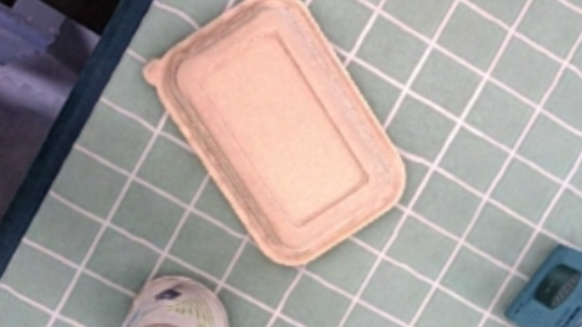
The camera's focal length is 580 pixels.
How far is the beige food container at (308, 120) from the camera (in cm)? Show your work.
Actual size ≈ 16.5 cm
Opposite edges: (215, 27), (349, 227)
Apparent size = √((349 − 215)² + (227 − 27)²) = 241 px
Distance from the camera = focal length × actual size / apparent size = 580 × 16.5 / 241 = 39.7 cm
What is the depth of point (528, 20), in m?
0.435
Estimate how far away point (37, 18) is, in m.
0.823
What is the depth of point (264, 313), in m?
0.441
